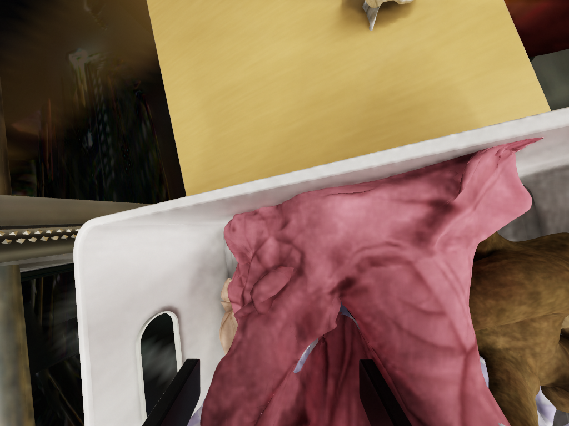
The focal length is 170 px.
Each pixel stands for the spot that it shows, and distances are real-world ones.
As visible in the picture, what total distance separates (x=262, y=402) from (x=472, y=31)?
0.368 meters

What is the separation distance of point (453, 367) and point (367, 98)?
259 millimetres

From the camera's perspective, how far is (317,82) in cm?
23.7

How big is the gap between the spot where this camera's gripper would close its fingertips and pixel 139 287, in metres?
0.143

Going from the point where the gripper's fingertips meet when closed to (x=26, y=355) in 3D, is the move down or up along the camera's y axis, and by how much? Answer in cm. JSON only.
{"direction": "down", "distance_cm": 5.0}

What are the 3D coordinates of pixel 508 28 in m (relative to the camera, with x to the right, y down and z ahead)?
(0.233, -0.193, 0.178)

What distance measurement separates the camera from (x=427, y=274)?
0.236ft

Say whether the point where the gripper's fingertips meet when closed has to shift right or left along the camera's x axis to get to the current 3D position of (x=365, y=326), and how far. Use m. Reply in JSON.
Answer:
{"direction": "right", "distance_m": 0.045}

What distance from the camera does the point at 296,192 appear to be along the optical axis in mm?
99

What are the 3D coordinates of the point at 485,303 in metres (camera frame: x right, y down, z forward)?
(0.104, 0.047, 0.088)

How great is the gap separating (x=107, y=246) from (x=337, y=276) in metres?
0.182

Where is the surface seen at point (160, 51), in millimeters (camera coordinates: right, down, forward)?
(-238, -309, 327)

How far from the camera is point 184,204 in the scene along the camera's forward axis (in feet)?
0.315

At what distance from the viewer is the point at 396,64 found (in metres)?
0.208

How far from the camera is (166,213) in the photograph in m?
0.111

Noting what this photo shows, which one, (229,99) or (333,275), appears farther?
(229,99)

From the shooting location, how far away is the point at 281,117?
9.91 inches

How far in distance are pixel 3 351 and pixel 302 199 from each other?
297mm

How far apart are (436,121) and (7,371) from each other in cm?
48.8

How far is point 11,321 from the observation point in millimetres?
160

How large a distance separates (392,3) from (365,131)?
0.158 m

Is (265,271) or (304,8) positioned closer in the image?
(265,271)

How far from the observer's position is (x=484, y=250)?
0.111 metres

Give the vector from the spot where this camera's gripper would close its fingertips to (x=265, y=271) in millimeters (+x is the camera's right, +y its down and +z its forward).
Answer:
(-10, -50, 9)

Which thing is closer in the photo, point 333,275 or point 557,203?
point 333,275

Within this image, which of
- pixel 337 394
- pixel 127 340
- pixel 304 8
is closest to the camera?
pixel 337 394

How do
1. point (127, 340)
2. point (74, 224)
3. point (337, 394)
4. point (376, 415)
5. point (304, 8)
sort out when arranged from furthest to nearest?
point (304, 8), point (74, 224), point (127, 340), point (337, 394), point (376, 415)
